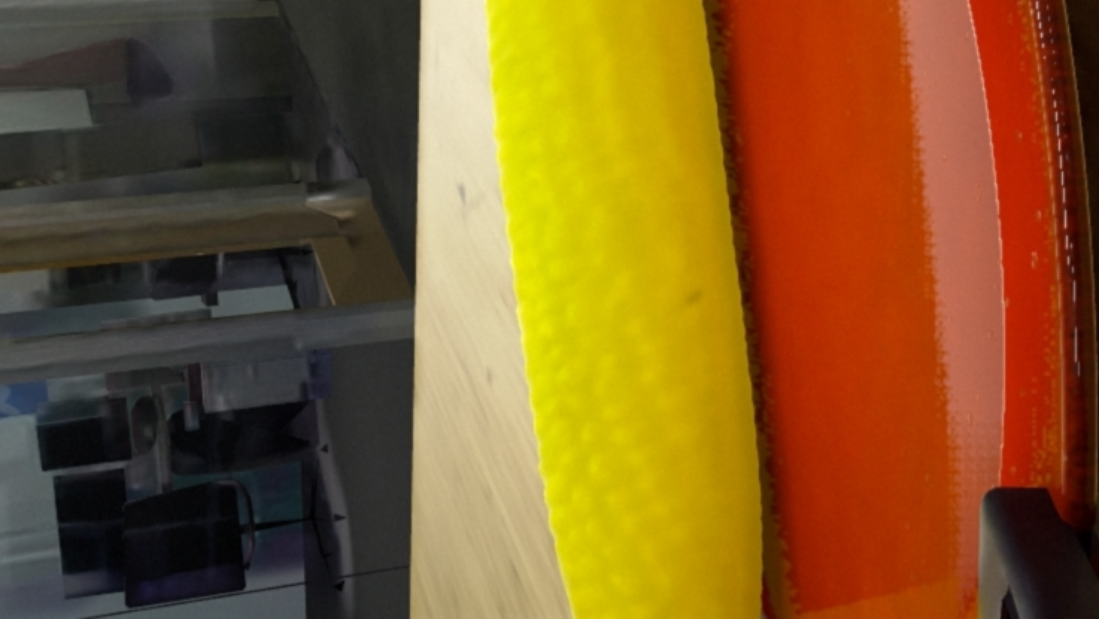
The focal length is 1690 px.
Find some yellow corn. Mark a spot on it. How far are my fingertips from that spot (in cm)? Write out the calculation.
Where the fingertips would meet: at (1051, 574), depth: about 16.9 cm
Yellow corn: at (567, 154), depth: about 30.4 cm
Ahead = object depth - fingertip depth = 30.4 - 16.9 = 13.5 cm
Right of the fingertips: about -5.9 cm
Down from the fingertips: about -4.5 cm
Distance = sqrt(ahead^2 + right^2 + down^2) = sqrt(13.5^2 + (-5.9)^2 + (-4.5)^2) = 15.4 cm
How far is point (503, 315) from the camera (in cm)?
56.1
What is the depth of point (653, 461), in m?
0.293
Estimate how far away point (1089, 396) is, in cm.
15.4
